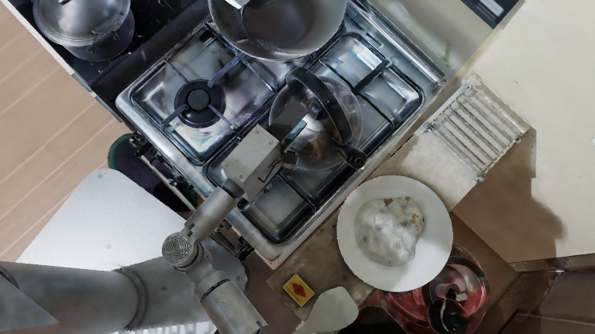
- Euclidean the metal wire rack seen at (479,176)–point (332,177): 29.6 cm.
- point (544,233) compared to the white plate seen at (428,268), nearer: The white plate seen at (428,268).
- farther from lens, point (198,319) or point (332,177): Point (198,319).
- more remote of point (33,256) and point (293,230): Point (33,256).
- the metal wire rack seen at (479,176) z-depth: 103.7 cm.
